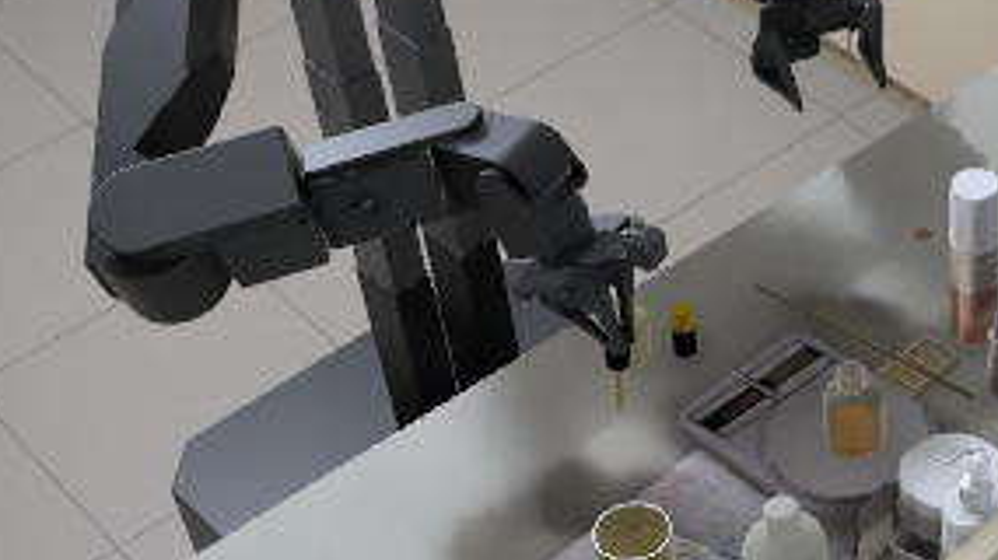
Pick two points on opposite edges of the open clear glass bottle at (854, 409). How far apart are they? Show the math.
Physical size ≈ 8.9 cm
Edges: (854, 360), (854, 457)
Apparent size = 457 - 360 = 97 px
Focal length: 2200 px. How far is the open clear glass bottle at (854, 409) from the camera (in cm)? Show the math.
Distance = focal length * physical size / apparent size = 2200 * 8.9 / 97 = 201.9 cm
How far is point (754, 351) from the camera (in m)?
2.15
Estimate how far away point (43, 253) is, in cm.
348.8
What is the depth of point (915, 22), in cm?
339.9
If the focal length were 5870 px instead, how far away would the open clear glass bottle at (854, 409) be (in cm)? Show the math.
Distance = focal length * physical size / apparent size = 5870 * 8.9 / 97 = 538.6 cm
